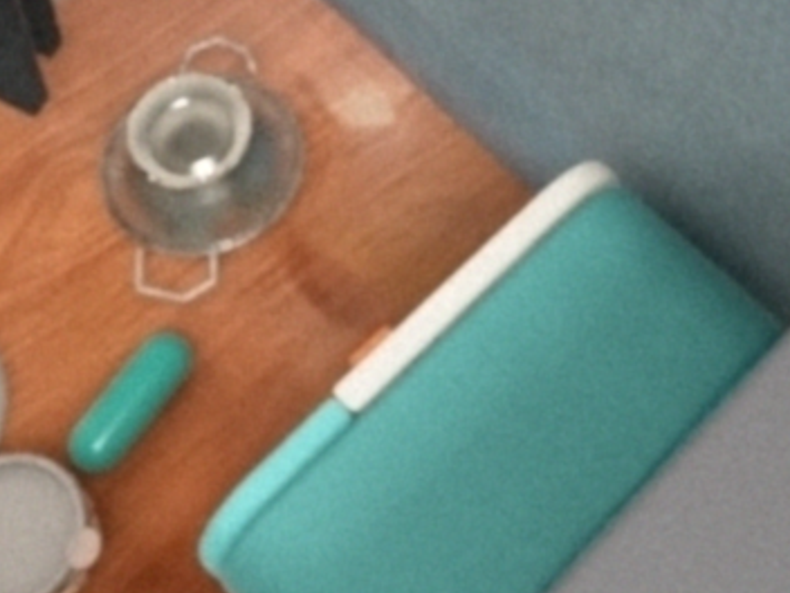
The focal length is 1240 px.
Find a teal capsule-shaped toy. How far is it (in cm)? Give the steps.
Pixel: (104, 421)
Edge pixels: (110, 386), (152, 419)
Span in the image = sqrt((152 - 110)^2 + (419 - 386)^2) = 53 px
True span ≈ 2.5 cm
Distance from the camera = focal length * true span / span in the image = 1240 * 2.5 / 53 = 58.5 cm
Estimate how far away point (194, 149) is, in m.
0.625
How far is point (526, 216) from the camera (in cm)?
48.8
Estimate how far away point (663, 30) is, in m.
0.453
